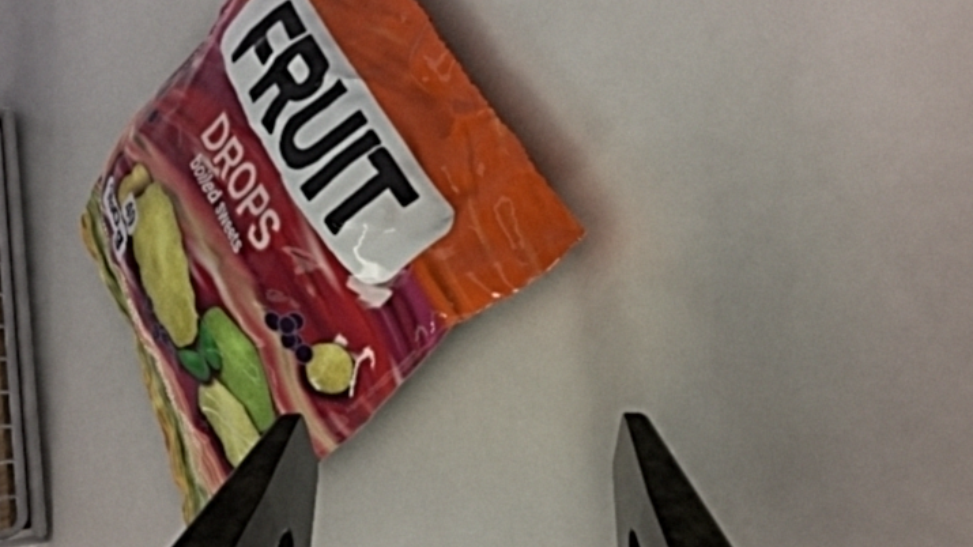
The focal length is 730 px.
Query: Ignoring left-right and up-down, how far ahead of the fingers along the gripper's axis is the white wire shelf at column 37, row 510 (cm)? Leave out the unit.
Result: 8.8
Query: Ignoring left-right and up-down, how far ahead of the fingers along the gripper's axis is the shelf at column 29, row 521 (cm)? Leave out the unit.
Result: 8.5
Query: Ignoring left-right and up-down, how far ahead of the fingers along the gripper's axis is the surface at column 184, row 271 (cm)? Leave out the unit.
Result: 8.4
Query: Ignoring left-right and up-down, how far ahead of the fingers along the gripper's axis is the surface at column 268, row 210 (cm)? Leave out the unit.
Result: 7.9
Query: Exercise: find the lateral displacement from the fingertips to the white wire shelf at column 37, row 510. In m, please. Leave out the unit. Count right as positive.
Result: -0.178
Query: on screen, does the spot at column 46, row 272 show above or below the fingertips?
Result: above
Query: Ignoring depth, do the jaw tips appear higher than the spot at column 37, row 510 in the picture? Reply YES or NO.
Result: YES
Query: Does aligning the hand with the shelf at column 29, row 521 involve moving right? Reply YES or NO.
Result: NO
